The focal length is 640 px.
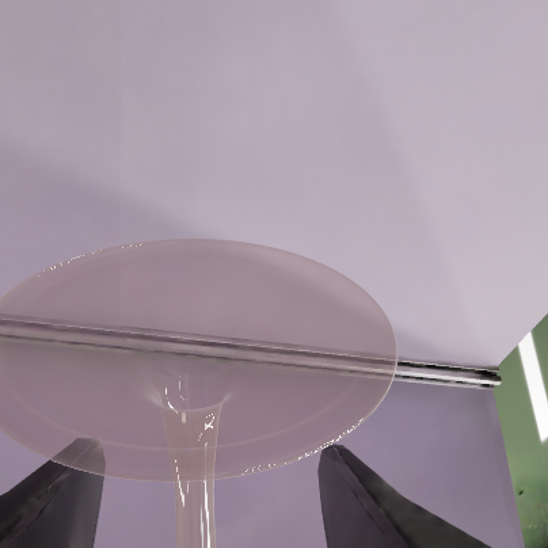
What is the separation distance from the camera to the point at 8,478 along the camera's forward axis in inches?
30.53

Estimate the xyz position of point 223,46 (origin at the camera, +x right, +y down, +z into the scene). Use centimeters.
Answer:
(-4.5, -19.4, 59.0)

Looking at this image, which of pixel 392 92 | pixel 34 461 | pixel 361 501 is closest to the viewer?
pixel 361 501

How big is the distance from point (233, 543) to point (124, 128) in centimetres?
51.0

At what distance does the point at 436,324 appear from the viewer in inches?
36.20

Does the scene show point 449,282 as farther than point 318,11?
Yes

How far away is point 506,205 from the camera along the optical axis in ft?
2.425

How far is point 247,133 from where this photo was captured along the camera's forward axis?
2.167ft

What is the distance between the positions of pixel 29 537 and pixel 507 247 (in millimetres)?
774

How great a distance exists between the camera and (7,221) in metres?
0.753

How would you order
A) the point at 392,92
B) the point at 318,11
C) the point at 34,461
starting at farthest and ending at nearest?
the point at 34,461
the point at 392,92
the point at 318,11

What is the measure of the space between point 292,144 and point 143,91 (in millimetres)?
154

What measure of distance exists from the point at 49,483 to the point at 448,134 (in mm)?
618

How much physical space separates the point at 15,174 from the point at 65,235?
0.099 metres

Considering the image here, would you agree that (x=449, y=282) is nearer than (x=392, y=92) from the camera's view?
No

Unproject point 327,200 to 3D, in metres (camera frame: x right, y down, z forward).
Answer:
(0.059, -0.079, 0.731)

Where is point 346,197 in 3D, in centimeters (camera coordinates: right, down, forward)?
(8.0, -8.1, 72.8)

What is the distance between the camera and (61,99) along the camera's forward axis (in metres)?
0.628

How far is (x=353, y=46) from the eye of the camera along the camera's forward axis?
0.591 m

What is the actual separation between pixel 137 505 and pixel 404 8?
62.5 centimetres

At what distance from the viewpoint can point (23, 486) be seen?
0.354 feet

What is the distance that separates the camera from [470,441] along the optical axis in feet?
3.073

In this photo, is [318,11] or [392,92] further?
[392,92]
